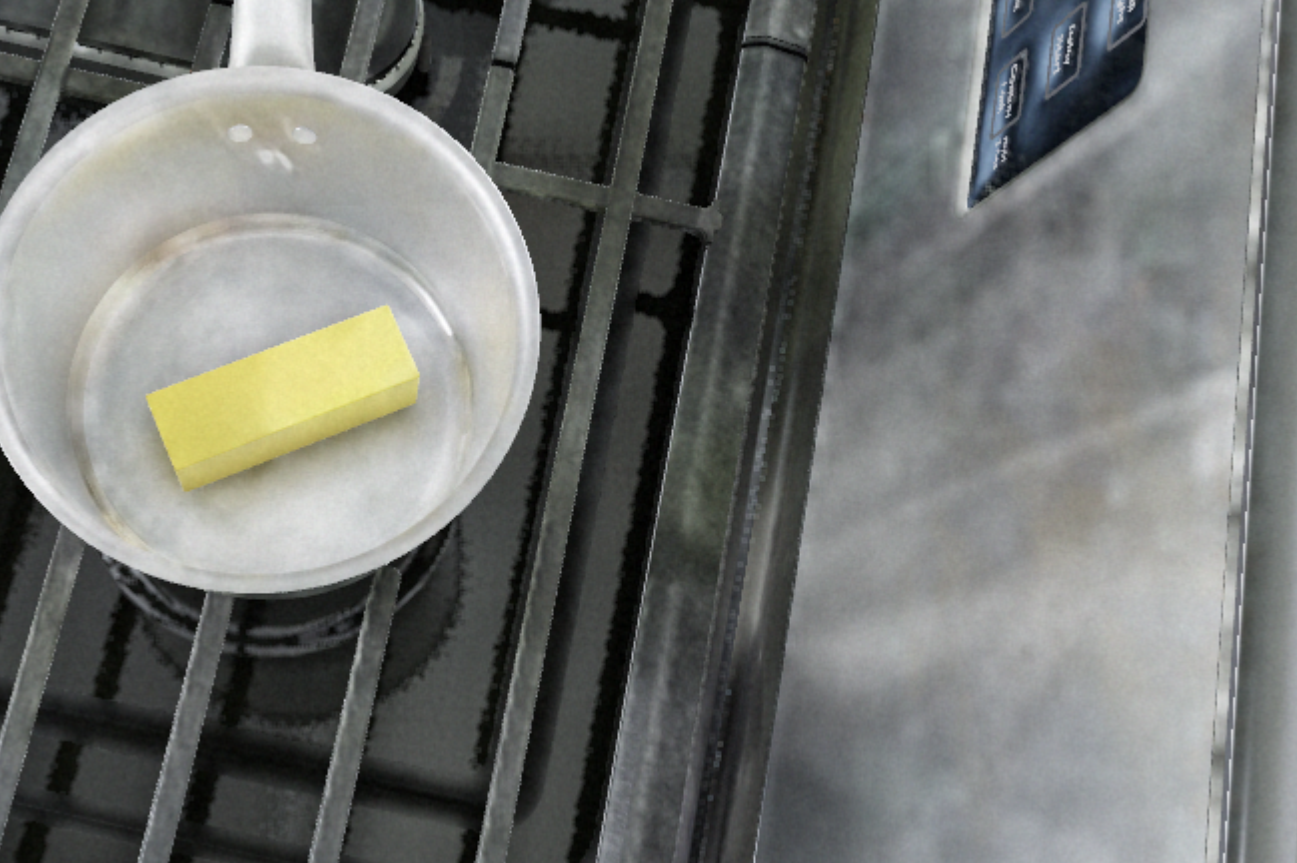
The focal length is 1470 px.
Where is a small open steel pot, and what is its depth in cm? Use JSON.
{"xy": [248, 232], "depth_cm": 49.3}
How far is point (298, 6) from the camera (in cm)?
43.4
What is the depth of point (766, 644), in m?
0.486
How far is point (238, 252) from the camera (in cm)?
49.1
